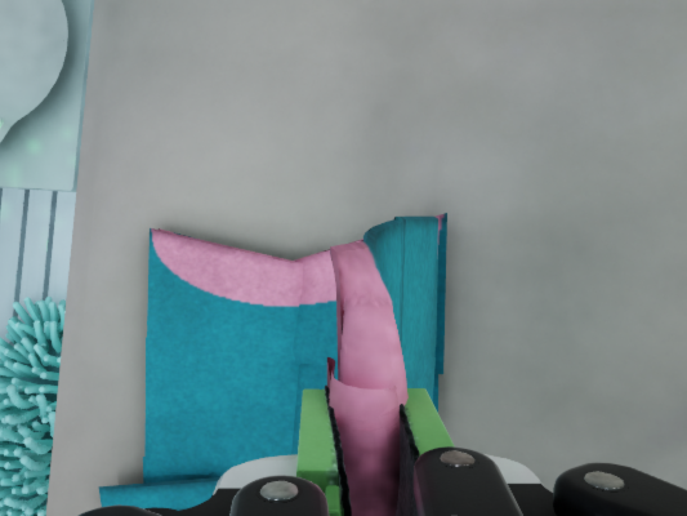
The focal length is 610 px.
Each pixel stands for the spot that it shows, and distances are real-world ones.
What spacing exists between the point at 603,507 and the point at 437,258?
0.212 meters

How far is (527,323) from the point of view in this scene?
308 mm

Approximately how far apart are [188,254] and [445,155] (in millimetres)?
149

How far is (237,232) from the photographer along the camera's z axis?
34.5cm

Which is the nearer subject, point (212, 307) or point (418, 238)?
point (418, 238)

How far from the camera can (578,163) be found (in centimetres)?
30.5

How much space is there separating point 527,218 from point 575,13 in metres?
0.104

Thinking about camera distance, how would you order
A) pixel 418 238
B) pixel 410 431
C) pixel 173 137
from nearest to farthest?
pixel 410 431 → pixel 418 238 → pixel 173 137

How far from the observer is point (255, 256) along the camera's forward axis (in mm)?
328

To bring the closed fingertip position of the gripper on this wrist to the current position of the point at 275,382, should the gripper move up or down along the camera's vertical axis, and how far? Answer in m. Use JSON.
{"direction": "down", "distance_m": 0.032}

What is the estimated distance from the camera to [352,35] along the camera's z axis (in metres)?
0.334

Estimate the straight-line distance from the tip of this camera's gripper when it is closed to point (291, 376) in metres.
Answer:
0.200

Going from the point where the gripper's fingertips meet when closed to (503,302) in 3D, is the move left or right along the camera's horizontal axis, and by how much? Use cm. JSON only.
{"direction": "right", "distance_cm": 7.7}

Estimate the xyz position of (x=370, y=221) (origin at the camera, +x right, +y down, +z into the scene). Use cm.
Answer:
(1.4, -2.0, 32.8)

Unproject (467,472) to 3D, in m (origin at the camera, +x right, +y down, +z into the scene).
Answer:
(0.016, 0.028, 0.082)

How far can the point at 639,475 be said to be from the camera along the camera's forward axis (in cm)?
8.2

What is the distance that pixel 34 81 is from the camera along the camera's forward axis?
19.42 inches

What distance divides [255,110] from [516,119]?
0.141m

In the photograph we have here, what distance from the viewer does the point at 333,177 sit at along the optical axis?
0.333 m

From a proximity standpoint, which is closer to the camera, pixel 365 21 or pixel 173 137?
pixel 365 21

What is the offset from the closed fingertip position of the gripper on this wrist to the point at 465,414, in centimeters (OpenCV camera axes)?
(5.8, 4.5, 18.8)

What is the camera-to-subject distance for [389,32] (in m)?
0.329

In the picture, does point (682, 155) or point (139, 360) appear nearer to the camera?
point (682, 155)

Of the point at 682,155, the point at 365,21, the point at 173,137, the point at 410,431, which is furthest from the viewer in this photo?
the point at 173,137

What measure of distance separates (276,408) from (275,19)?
0.215 metres

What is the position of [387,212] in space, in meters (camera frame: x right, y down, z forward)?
(0.023, -0.024, 0.326)

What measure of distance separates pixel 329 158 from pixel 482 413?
0.156m
